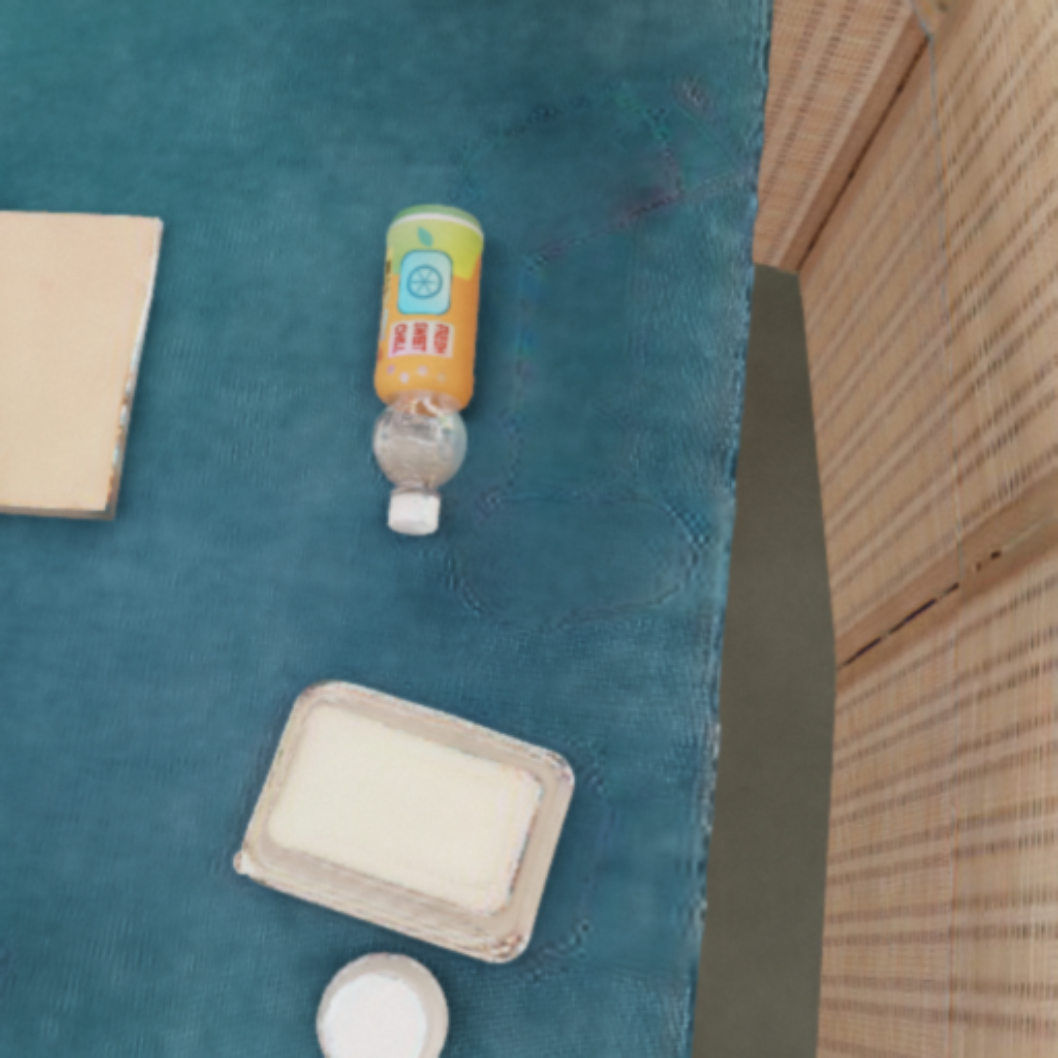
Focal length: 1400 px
gripper opening for the orange juice bottle at (426,304): 60 millimeters
true length of the orange juice bottle at (426,304): 185 millimeters
